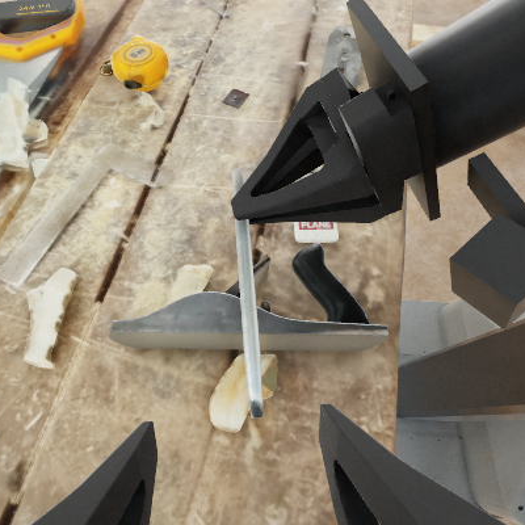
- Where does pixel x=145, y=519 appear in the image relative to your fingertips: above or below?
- below
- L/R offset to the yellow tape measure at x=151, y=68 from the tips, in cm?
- 9.3 cm left
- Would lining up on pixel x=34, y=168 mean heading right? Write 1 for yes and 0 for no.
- 0
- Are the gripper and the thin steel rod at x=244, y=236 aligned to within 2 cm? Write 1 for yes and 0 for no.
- 0
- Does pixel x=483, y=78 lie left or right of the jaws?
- right
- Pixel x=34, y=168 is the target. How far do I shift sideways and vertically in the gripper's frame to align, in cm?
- 24.4 cm left and 5.3 cm up
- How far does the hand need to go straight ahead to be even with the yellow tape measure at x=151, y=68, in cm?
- 39.2 cm
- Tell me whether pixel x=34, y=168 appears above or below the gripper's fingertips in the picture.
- above
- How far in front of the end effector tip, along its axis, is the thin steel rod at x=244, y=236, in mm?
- 107 mm
